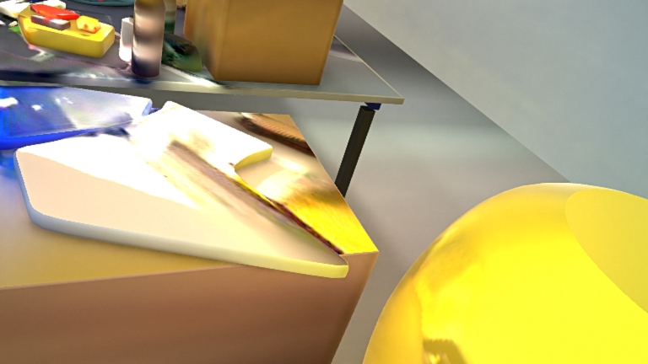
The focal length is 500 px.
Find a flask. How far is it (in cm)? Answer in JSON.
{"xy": [143, 56], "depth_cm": 105.9}
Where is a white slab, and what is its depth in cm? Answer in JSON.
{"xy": [170, 184], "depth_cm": 81.7}
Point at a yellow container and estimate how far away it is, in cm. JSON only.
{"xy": [48, 35], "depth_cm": 106.6}
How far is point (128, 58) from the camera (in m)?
1.126
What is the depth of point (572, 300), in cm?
68.8
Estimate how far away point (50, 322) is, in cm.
67.4
